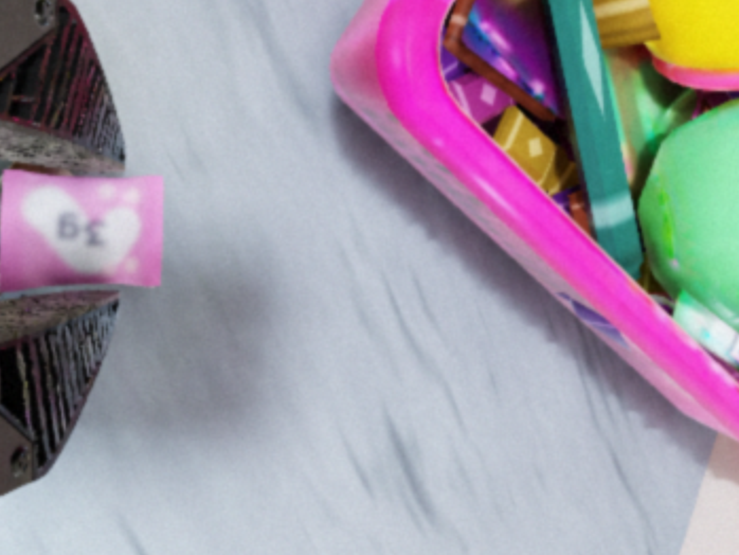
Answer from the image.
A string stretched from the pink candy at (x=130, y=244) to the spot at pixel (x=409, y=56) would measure 3.1in.
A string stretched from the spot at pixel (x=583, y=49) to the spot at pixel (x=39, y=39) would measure 7.7in.
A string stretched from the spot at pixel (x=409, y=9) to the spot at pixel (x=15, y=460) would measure 5.0in.
